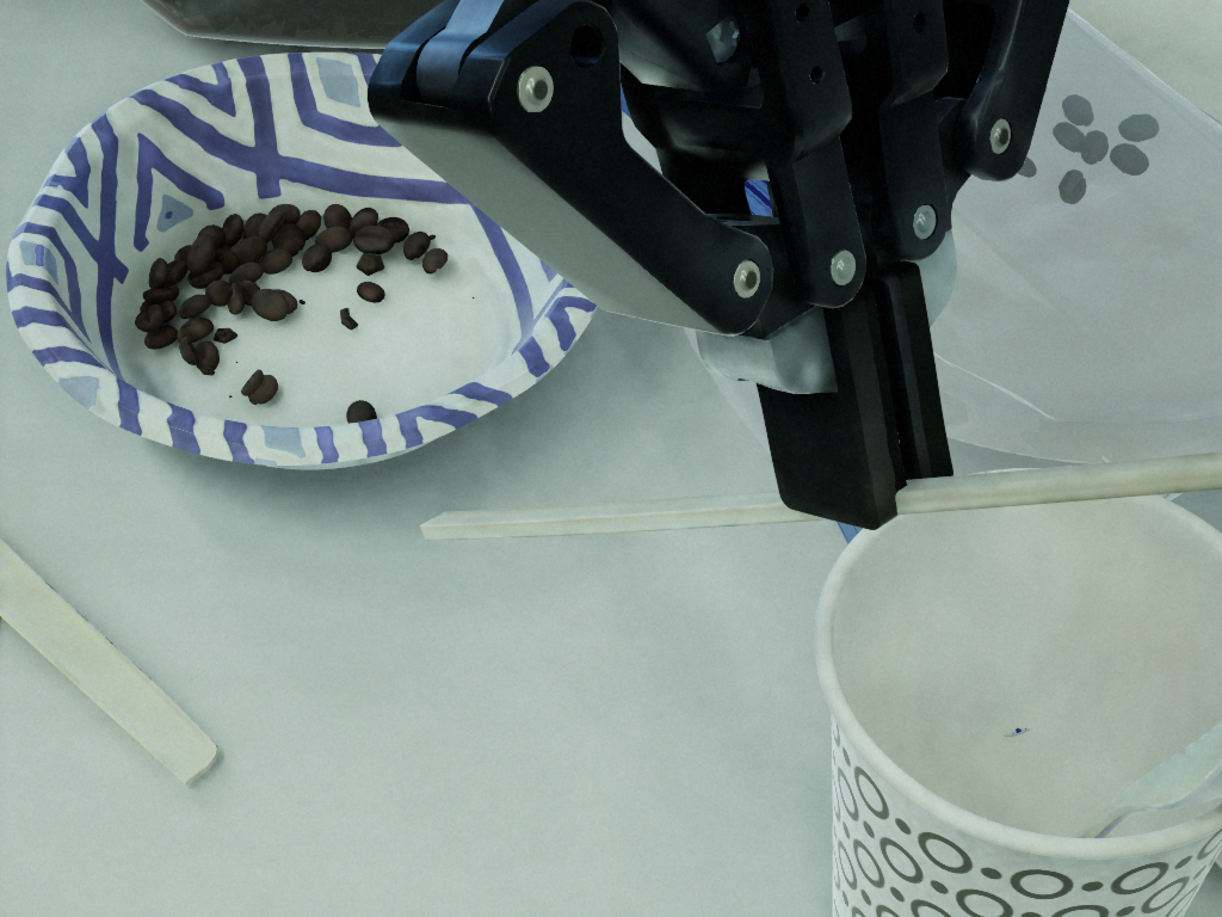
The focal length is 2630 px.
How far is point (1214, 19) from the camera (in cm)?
77.8
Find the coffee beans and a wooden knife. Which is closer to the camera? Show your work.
Coffee beans: pixel (337, 231), depth ≈ 70.6 cm
Wooden knife: pixel (91, 674), depth ≈ 60.5 cm
Comparison: 60.5 < 70.6
Answer: wooden knife
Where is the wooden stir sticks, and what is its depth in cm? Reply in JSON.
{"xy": [979, 492], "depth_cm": 38.3}
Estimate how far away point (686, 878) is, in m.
0.58
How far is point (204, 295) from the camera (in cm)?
68.8
